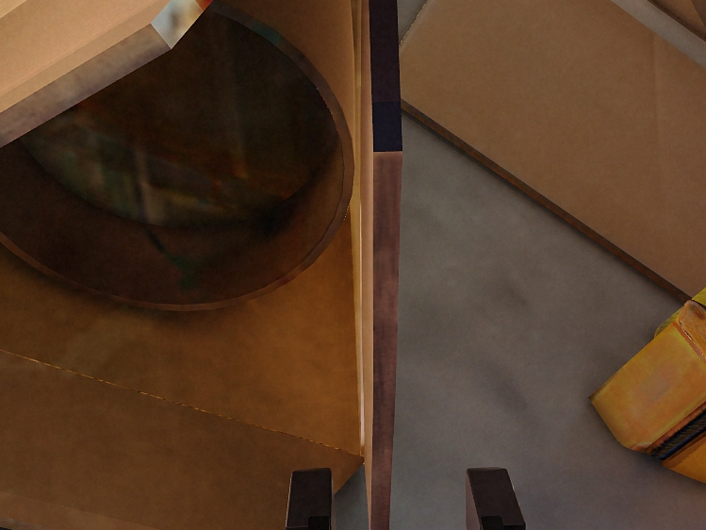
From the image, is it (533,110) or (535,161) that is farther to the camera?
(533,110)

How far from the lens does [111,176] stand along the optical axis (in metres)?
0.30

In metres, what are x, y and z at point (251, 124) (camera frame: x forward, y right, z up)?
(0.282, -0.033, 0.046)

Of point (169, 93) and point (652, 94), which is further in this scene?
point (652, 94)

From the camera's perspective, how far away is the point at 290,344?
321 millimetres

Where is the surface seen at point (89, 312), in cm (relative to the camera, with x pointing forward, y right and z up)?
(28.2, -8.6, -1.6)

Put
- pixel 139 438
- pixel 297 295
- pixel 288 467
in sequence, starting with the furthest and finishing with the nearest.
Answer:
pixel 297 295 → pixel 288 467 → pixel 139 438

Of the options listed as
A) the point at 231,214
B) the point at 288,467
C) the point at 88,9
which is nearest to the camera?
the point at 88,9

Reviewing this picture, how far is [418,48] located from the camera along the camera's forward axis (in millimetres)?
568

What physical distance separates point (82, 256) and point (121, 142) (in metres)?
0.04

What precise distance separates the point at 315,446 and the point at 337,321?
0.06 meters

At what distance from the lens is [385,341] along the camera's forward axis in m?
0.18

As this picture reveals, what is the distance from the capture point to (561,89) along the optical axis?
656 millimetres

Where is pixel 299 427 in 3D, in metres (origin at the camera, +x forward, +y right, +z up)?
(0.295, -0.018, -0.056)

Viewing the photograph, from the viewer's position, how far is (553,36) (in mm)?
732

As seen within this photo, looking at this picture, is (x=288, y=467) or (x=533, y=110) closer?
(x=288, y=467)

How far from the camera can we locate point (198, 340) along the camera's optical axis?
0.30 meters

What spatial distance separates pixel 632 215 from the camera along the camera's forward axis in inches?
22.33

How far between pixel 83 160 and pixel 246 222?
0.199ft

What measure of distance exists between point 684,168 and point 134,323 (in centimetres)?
52.4

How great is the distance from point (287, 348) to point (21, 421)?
4.04 inches

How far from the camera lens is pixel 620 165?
2.017ft
